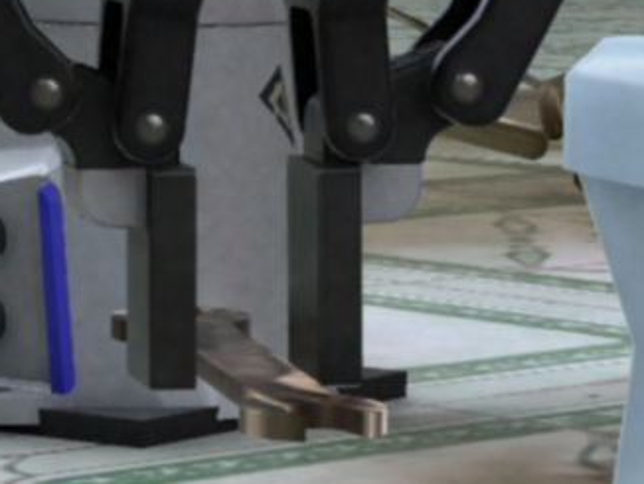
range to pixel x=328, y=28	0.742 meters
straight-line distance pixel x=317, y=228 to the wrench at x=297, y=403	0.048 meters
sensor-to-wrench at x=297, y=403 distance	0.708 meters
pixel x=261, y=198 to pixel x=346, y=70 straight line	0.855 meters
distance from camera to pixel x=236, y=253	1.590 meters
